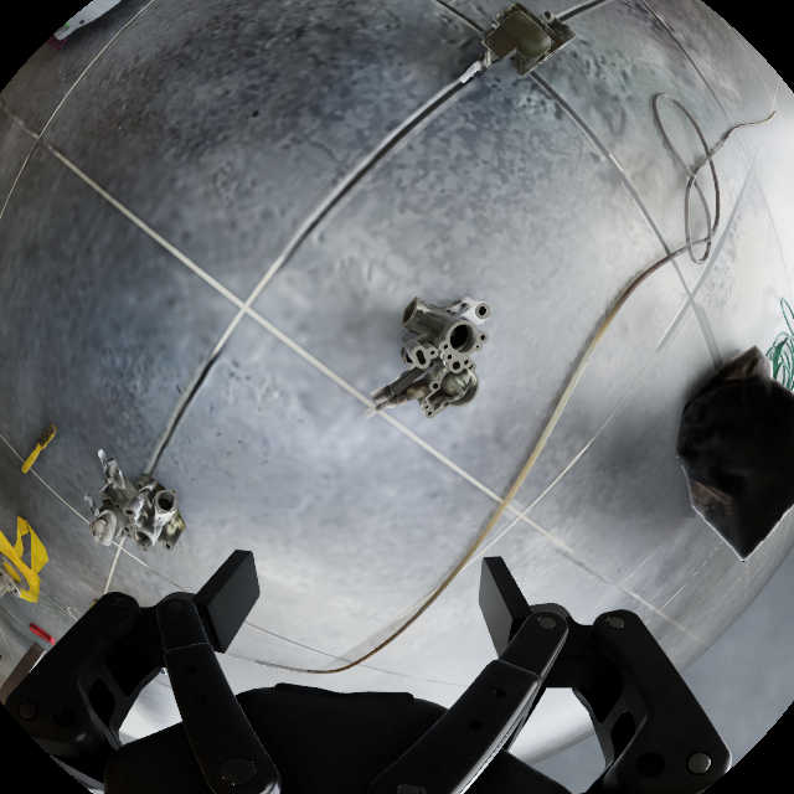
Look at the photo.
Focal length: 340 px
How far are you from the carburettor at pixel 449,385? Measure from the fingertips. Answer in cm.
My estimate: 22.1 cm.
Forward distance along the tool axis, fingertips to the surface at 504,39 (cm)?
8.5 cm ahead.
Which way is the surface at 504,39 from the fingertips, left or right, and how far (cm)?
11.1 cm to the right, roughly.
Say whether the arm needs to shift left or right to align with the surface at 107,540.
The surface at 107,540? left.
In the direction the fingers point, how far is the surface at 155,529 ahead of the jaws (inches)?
That'd be 6.7 in.
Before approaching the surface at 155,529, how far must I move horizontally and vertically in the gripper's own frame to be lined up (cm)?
It's 26.2 cm to the left and 9.6 cm down.
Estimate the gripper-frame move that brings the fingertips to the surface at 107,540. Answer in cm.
In the end effector's own frame, reaching the surface at 107,540 takes a move of 30.9 cm to the left, 10.2 cm down and 12.8 cm forward.
